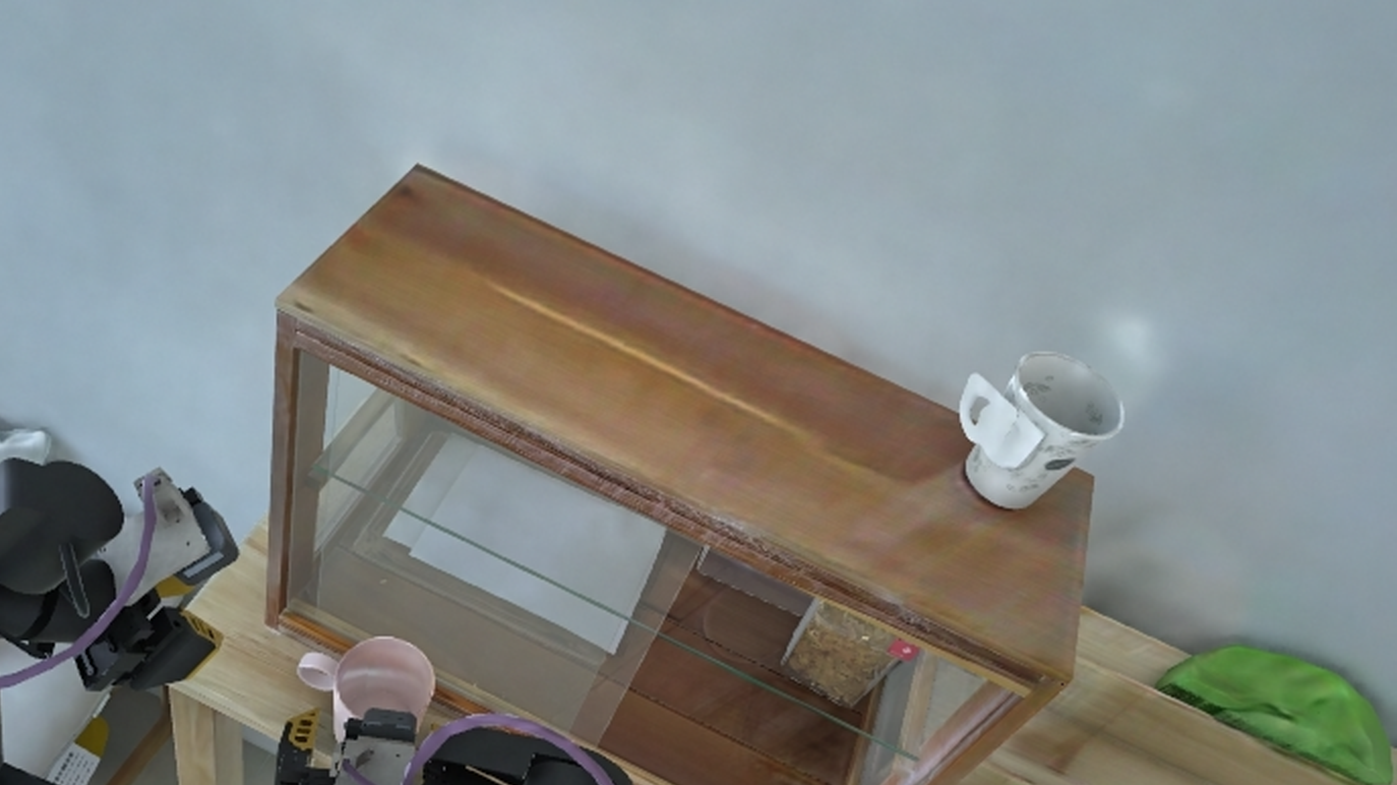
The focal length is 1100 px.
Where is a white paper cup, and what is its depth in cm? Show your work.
Pixel: (1027, 448)
Endpoints: (966, 467), (1089, 366)
Apparent span = sqrt((1089 - 966)**2 + (467 - 366)**2) = 159 px
True span ~ 10.7 cm
Distance = focal length * true span / apparent span = 1100 * 10.7 / 159 = 74.0 cm
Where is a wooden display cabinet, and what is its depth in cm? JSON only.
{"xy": [464, 293], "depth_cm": 78.0}
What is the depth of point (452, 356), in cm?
73.7
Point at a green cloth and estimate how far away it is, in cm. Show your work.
Pixel: (1261, 700)
Endpoints: (1191, 656), (1390, 748)
Apparent span = sqrt((1390 - 1191)**2 + (748 - 656)**2) = 219 px
True span ~ 19.0 cm
Distance = focal length * true span / apparent span = 1100 * 19.0 / 219 = 95.4 cm
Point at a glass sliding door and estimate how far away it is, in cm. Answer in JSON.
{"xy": [627, 647], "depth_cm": 86.7}
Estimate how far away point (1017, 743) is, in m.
1.007
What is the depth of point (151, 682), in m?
0.758
